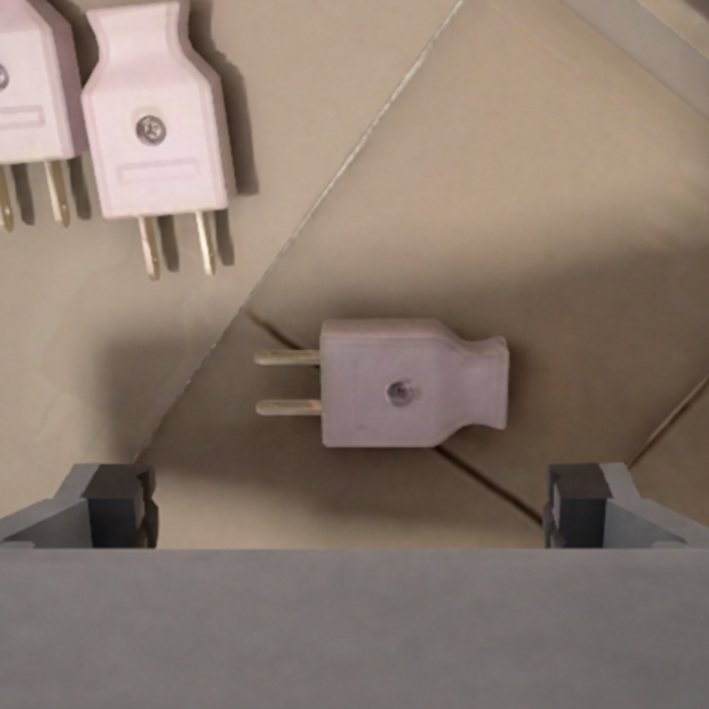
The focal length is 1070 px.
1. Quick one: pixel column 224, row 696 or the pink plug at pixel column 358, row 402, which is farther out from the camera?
the pink plug at pixel column 358, row 402
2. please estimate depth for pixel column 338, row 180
around 24.1 cm
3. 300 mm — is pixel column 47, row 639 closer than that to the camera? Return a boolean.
true
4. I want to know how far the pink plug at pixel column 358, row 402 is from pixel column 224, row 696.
around 12.3 cm
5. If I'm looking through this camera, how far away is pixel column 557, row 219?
around 24.2 cm
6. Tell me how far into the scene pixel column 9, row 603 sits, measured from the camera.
around 14.3 cm
